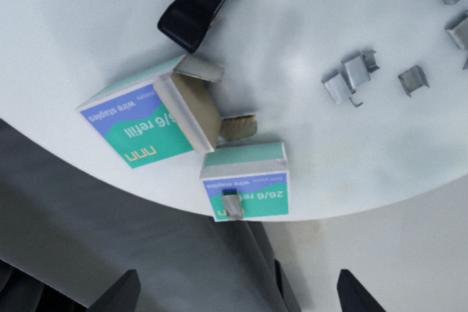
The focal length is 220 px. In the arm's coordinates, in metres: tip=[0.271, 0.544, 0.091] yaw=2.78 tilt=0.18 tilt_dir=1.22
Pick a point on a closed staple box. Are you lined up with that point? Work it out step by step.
Closed staple box: pixel (270, 174)
Going straight down, the gripper lands at: (242, 175)
Gap right in the image: about 0.020 m
Gap up in the image: about 0.000 m
Image right, in the arm's axes = (cos(yaw), sin(yaw)) = (cos(2.78), sin(2.78)) = (-0.935, 0.354)
Image up, in the arm's axes = (-sin(yaw), cos(yaw)) = (-0.354, -0.935)
Move = gap right * image right + gap up * image up = 0.020 * (-0.935, 0.354) + 0.000 * (-0.354, -0.935) = (-0.019, 0.007) m
Goal = tip + move = (0.271, 0.544) + (-0.019, 0.007) = (0.252, 0.551) m
Distance to move = sqrt((-0.019)^2 + 0.007^2) = 0.02025 m
Lined up (within 0.02 m)? 0.02025 >= 0.02, so no
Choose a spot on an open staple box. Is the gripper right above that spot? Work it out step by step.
Open staple box: pixel (154, 111)
Going straight down, the gripper lands at: (242, 175)
Gap right in the image: about -0.050 m
Gap up in the image: about 0.051 m
Image right, in the arm's axes = (cos(yaw), sin(yaw)) = (cos(2.78), sin(2.78)) = (-0.935, 0.354)
Image up, in the arm's axes = (-sin(yaw), cos(yaw)) = (-0.354, -0.935)
Move = gap right * image right + gap up * image up = -0.050 * (-0.935, 0.354) + 0.051 * (-0.354, -0.935) = (0.029, -0.065) m
Goal = tip + move = (0.271, 0.544) + (0.029, -0.065) = (0.300, 0.479) m
Distance to move = sqrt(0.029^2 + (-0.065)^2) = 0.071 m
Lined up (within 0.02 m)? 0.071 >= 0.02, so no
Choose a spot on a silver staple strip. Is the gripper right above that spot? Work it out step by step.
Silver staple strip: pixel (340, 94)
Going straight down, the gripper lands at: (242, 175)
Gap right in the image: about 0.068 m
Gap up in the image: about 0.050 m
Image right, in the arm's axes = (cos(yaw), sin(yaw)) = (cos(2.78), sin(2.78)) = (-0.935, 0.354)
Image up, in the arm's axes = (-sin(yaw), cos(yaw)) = (-0.354, -0.935)
Move = gap right * image right + gap up * image up = 0.068 * (-0.935, 0.354) + 0.050 * (-0.354, -0.935) = (-0.081, -0.023) m
Goal = tip + move = (0.271, 0.544) + (-0.081, -0.023) = (0.190, 0.521) m
Distance to move = sqrt((-0.081)^2 + (-0.023)^2) = 0.084 m
Lined up (within 0.02 m)? 0.084 >= 0.02, so no
